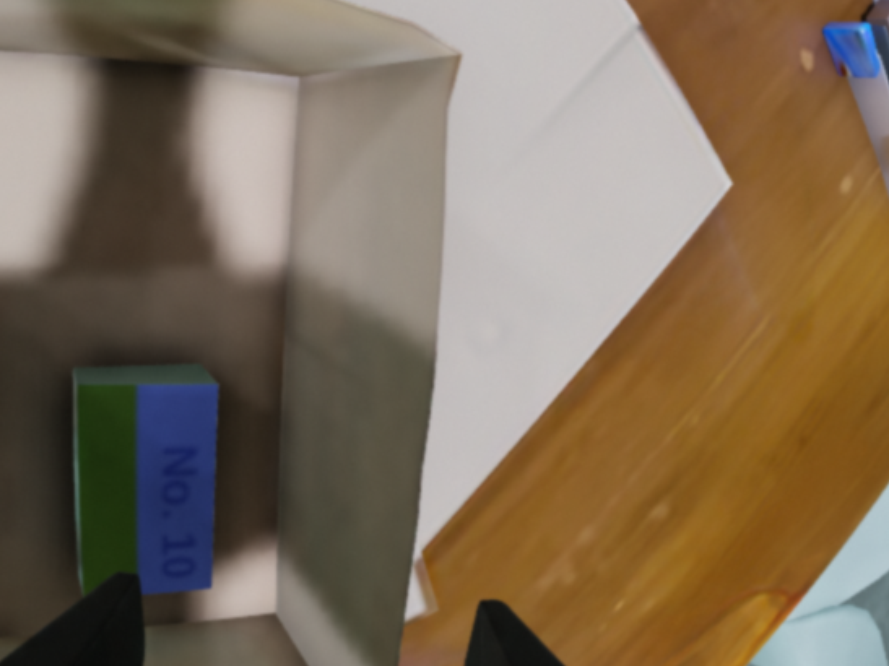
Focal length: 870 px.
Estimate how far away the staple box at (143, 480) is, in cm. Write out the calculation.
True size: about 3.2 cm
Edges: (75, 480), (214, 480)
Apparent size = 214 - 75 = 139 px
Depth = focal length * true size / apparent size = 870 * 3.2 / 139 = 20.0 cm
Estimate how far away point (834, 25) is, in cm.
26.8
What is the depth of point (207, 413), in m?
0.191
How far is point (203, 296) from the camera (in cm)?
20.3
